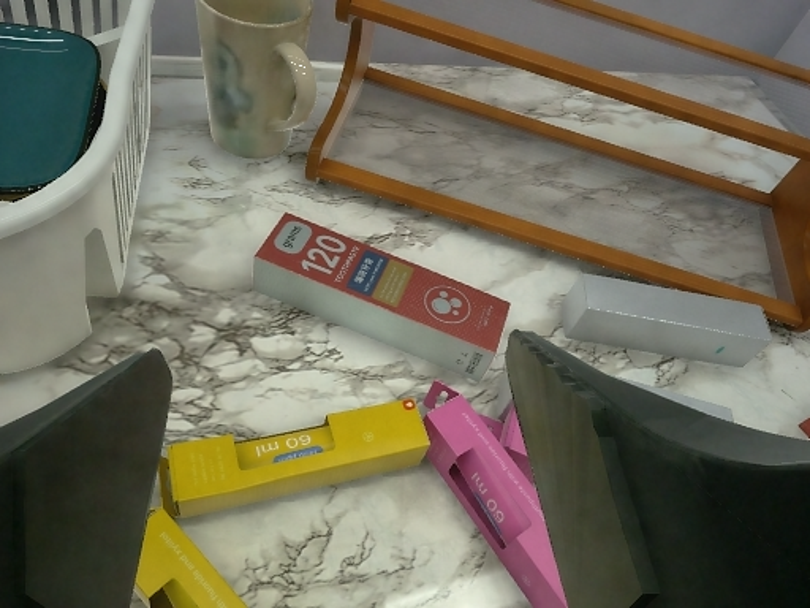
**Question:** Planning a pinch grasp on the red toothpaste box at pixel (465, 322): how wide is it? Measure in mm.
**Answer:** 67 millimeters.

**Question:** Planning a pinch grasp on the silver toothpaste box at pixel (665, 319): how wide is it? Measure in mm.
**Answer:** 57 millimeters.

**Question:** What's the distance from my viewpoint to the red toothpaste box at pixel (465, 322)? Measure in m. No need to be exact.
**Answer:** 0.47 meters.

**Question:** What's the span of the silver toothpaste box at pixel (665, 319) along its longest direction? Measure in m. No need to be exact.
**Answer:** 0.18 meters.

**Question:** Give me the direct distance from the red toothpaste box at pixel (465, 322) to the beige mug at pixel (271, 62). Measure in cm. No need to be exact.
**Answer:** 26 centimeters.

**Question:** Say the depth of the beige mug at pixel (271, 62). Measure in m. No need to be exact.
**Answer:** 0.51 meters.

